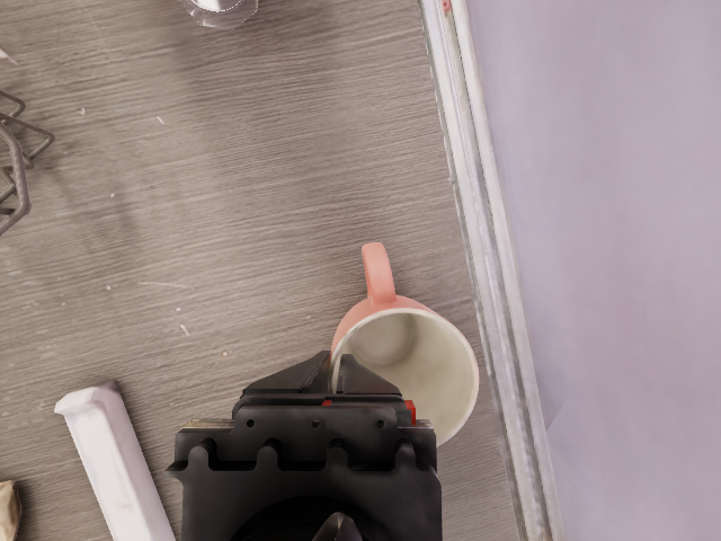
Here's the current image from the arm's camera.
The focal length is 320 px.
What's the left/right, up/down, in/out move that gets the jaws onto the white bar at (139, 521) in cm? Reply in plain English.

Your fingertips get to the white bar at (139, 521) if you move the hand 15.7 cm to the left, 12.6 cm down and 6.2 cm forward.

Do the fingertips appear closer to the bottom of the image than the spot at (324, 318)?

Yes.

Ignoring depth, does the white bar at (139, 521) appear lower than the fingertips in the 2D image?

Yes.

